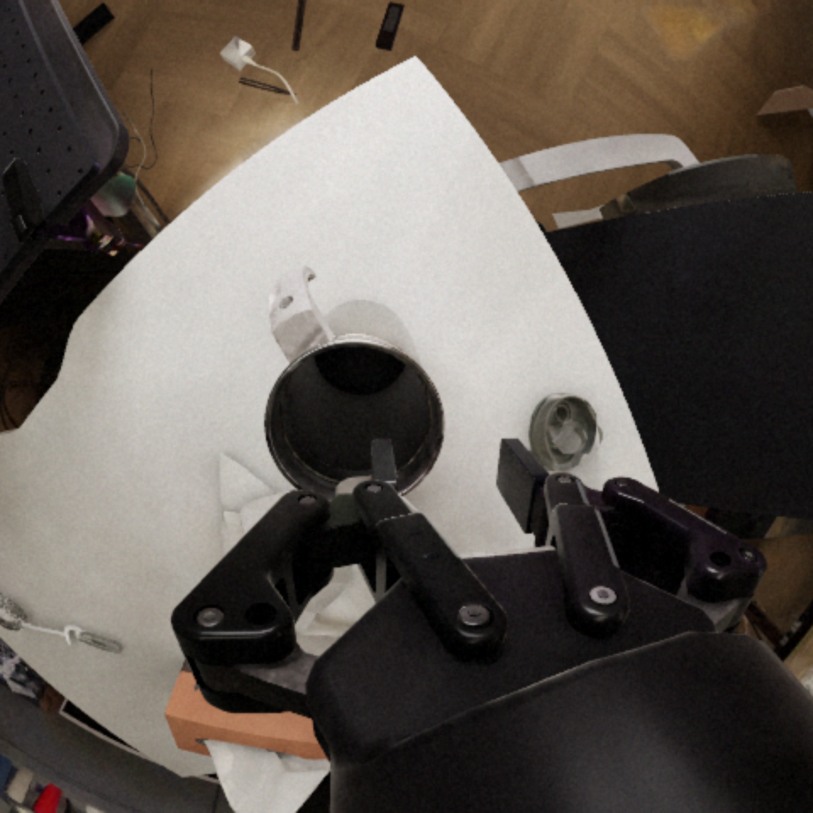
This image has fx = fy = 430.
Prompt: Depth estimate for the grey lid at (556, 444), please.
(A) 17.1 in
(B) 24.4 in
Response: A

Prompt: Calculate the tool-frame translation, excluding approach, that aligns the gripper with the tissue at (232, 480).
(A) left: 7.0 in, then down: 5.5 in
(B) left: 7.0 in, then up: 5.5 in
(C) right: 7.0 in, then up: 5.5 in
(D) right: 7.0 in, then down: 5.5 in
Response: A

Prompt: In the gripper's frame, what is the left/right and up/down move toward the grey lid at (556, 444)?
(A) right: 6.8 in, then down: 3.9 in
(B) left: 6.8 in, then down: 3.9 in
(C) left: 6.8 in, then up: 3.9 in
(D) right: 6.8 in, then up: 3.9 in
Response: A

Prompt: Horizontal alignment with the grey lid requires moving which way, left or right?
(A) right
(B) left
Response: A

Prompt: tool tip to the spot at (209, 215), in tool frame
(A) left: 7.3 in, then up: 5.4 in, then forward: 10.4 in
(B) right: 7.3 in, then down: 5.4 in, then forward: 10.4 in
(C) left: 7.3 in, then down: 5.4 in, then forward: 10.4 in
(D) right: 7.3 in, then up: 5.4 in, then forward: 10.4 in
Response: A

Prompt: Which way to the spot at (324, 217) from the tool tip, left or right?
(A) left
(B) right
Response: A

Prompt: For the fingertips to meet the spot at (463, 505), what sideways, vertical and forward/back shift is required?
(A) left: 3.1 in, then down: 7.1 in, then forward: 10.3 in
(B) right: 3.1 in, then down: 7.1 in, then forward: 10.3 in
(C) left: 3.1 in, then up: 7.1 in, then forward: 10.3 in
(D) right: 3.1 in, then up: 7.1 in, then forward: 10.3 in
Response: B

